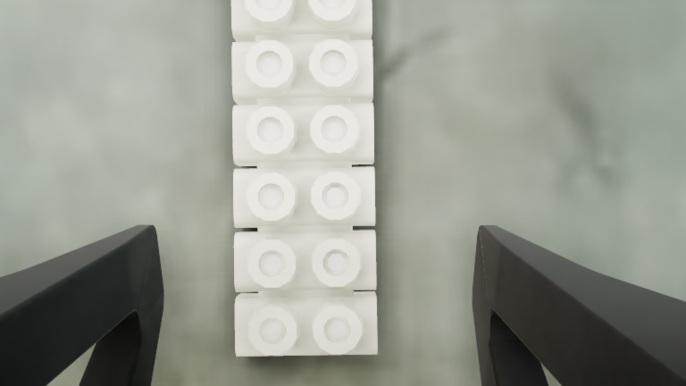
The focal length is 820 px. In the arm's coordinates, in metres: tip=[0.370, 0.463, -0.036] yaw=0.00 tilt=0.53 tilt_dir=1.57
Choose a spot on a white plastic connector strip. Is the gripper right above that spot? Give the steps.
White plastic connector strip: pixel (308, 121)
Where the gripper would land: (318, 259)
Gap right in the picture ≈ -0.002 m
Gap up in the picture ≈ 0.022 m
Picture right, in the arm's axes = (cos(yaw), sin(yaw)) = (cos(0.00), sin(0.00)) = (1.000, 0.000)
Picture up, in the arm's axes = (-sin(yaw), cos(yaw)) = (0.000, 1.000)
Move = gap right × picture right + gap up × picture up = -0.002 × (1.000, 0.000) + 0.022 × (0.000, 1.000) = (-0.002, 0.022) m
Goal = tip + move = (0.370, 0.463) + (-0.002, 0.022) = (0.368, 0.485) m
Distance to move = √((-0.002)² + 0.022²) = 0.022 m
Lined up (within 0.02 m)? 0.022 ≥ 0.02, so no
